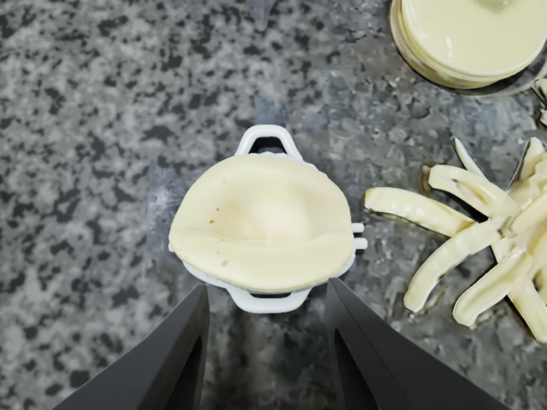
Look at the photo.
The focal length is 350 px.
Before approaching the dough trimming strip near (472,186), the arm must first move 9.8 cm right and 0.5 cm up.
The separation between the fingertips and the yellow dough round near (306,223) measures 6.0 cm.
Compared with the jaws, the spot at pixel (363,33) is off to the right.
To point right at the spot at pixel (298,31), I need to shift 1.9 cm right and 6.8 cm up.
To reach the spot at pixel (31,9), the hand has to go left.
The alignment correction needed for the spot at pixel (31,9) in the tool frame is 12.3 cm left and 7.9 cm up.
